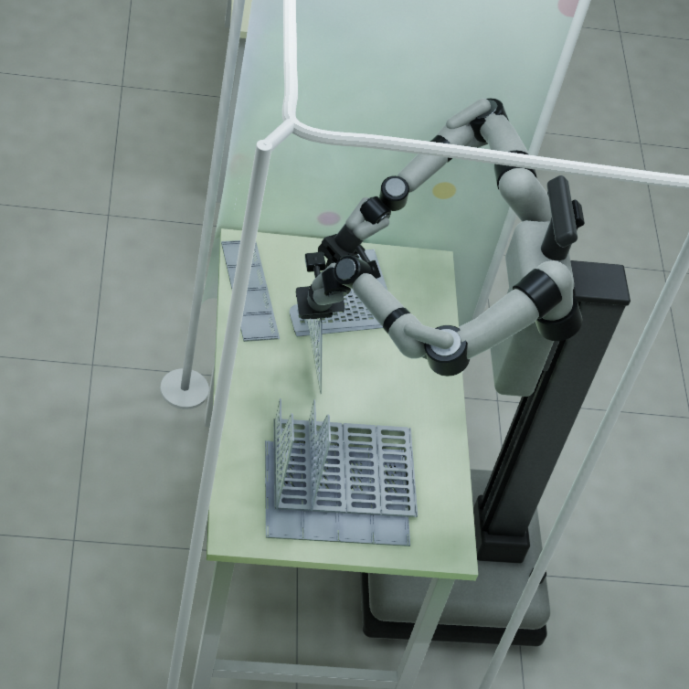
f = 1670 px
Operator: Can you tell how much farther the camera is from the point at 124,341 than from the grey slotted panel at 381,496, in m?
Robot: roughly 1.13 m
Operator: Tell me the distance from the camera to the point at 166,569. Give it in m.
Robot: roughly 4.43 m
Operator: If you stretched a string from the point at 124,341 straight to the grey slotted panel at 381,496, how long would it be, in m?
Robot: roughly 1.39 m
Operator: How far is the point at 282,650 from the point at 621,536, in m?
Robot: roughly 1.06 m
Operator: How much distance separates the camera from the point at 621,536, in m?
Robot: roughly 4.74 m
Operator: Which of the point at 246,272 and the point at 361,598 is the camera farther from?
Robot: the point at 361,598
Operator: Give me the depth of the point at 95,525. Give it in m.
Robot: roughly 4.48 m
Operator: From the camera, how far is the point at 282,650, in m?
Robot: roughly 4.33 m
